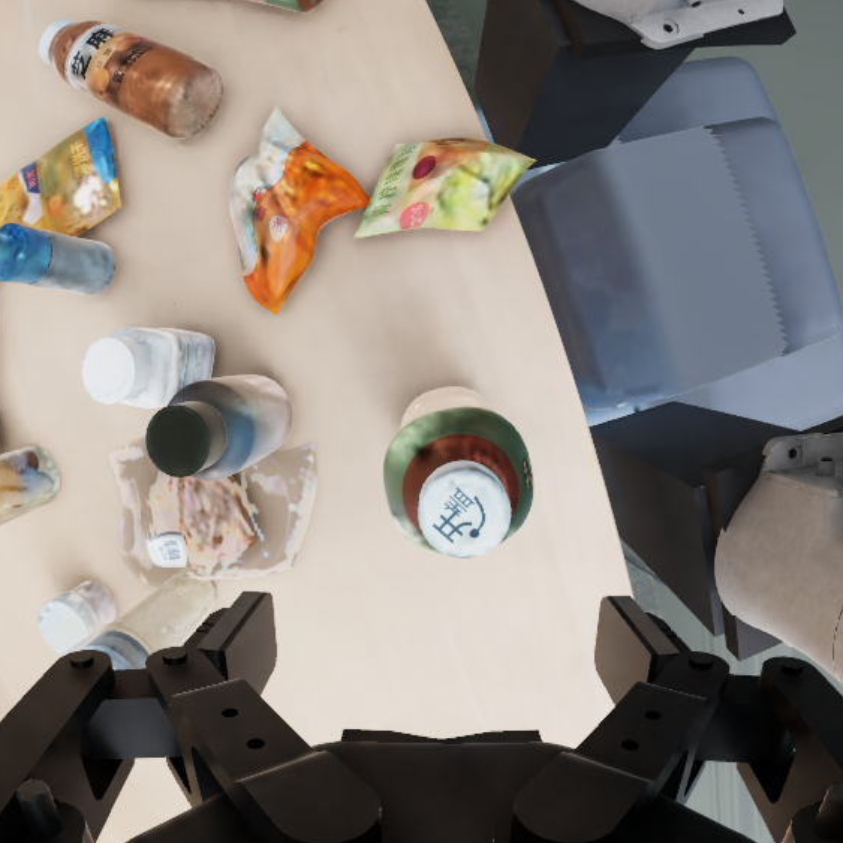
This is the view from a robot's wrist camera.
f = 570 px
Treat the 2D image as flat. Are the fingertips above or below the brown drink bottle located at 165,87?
The fingertips appear below the brown drink bottle located at 165,87 in the 2D image.
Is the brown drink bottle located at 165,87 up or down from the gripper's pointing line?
For pointing at the brown drink bottle located at 165,87, the required vertical shift in the gripper frame is up.
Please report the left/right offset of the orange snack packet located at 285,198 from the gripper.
It comes to 0.099 metres to the left.
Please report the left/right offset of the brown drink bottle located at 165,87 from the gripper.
It comes to 0.180 metres to the left.
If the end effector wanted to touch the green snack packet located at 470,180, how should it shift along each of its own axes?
Go 0.025 metres to the right, 0.197 metres up and 0.228 metres forward.
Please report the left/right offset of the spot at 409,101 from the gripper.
It comes to 0.017 metres to the left.
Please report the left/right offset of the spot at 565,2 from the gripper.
It comes to 0.097 metres to the right.
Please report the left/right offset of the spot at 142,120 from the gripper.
It comes to 0.207 metres to the left.
